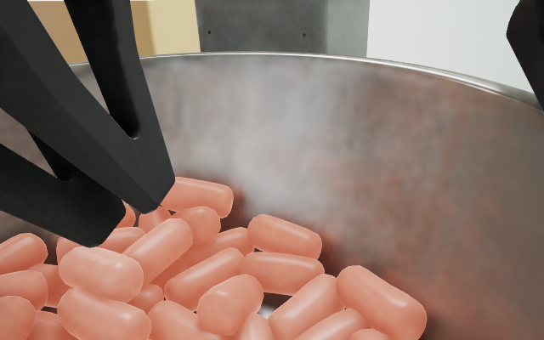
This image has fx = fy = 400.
the pink sausage at [407, 315] distance from lens: 13.9 cm
the point at [419, 121] distance from lens: 16.4 cm
the point at [54, 106] distance from lens: 6.5 cm
